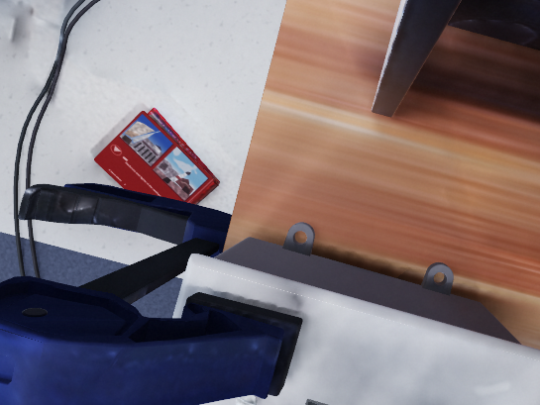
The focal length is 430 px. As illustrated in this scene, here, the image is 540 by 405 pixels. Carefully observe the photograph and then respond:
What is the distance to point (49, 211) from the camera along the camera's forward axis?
0.806 feet

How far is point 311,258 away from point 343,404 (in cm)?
6.6

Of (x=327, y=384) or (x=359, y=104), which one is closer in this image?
(x=327, y=384)

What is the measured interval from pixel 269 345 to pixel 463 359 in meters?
0.061

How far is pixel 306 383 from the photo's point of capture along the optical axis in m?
0.138

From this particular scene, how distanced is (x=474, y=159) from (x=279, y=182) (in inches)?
3.48

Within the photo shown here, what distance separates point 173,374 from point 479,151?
0.148 meters

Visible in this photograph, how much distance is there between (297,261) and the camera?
177 mm

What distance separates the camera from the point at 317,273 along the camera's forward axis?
167 mm

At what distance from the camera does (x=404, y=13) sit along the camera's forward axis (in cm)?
8.3

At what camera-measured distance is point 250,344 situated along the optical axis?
0.386 ft

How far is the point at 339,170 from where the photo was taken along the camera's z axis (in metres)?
0.191

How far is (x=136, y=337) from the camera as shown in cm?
11.1

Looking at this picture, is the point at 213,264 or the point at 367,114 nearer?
the point at 213,264

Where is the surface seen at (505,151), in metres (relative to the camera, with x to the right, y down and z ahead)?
(0.106, -0.023, 0.176)

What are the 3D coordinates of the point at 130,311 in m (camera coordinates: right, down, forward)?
(-0.034, 0.028, 0.121)

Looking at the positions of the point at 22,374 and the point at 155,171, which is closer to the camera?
the point at 22,374
